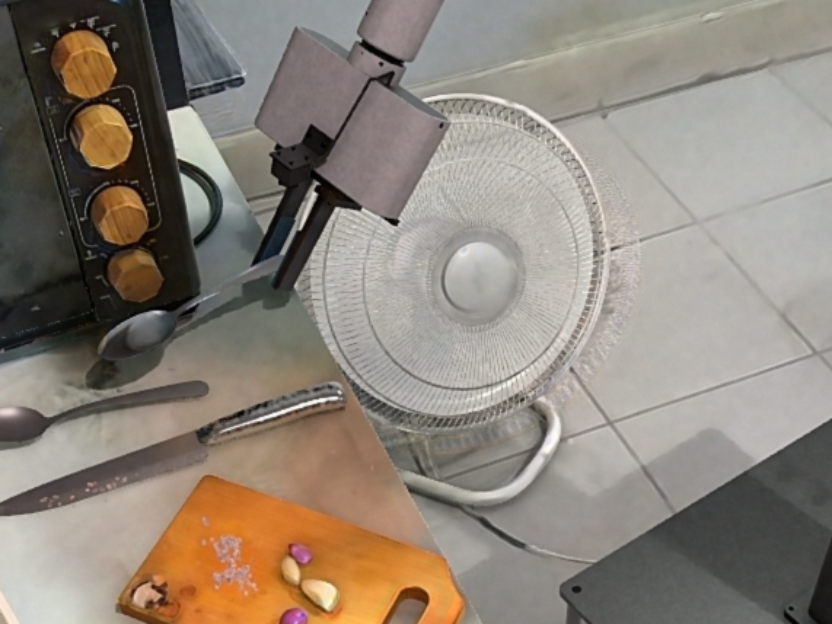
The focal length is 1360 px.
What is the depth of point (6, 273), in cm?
109.5
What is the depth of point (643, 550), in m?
1.78
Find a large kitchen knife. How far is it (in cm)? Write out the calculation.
Location: (25, 505)
Opposite edges: (4, 516), (343, 389)
Size in pixels = √((343 − 4)² + (516 − 389)²) = 362 px
Real size ≈ 28.7 cm
Depth = focal length × real size / size in pixels = 1360 × 28.7 / 362 = 107.8 cm
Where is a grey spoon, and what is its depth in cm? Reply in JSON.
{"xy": [158, 324], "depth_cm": 111.8}
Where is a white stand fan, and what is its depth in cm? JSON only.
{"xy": [481, 308], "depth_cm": 197.2}
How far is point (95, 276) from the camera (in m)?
1.13
